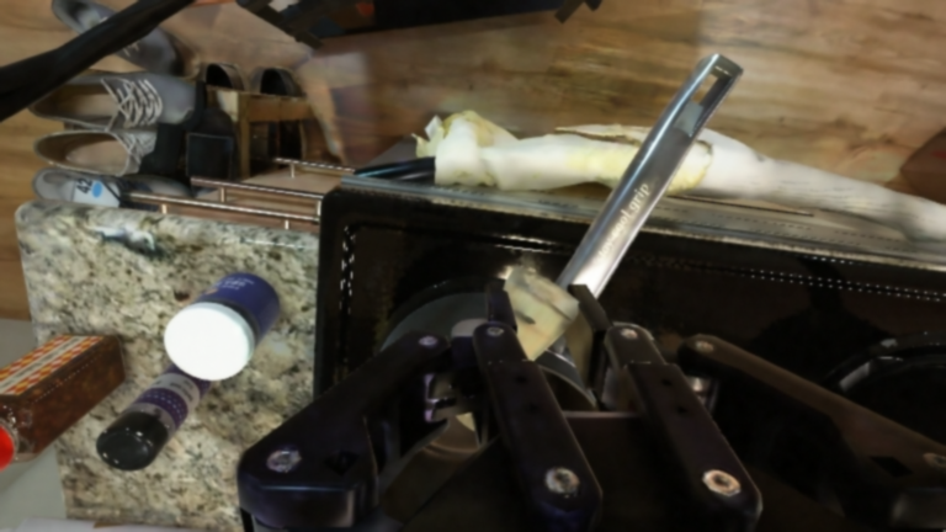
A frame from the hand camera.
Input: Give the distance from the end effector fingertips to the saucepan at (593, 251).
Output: 4.3 in
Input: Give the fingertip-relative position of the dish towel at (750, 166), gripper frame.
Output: right: 9.7 in, up: 0.6 in and forward: 10.6 in
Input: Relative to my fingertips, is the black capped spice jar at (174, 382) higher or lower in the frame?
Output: lower
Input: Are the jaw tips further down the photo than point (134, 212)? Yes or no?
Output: yes
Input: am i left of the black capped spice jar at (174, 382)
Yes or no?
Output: no
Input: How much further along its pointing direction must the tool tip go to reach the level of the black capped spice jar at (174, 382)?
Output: 8.2 in
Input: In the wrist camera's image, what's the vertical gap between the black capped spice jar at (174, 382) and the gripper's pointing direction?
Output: down: 6.6 in
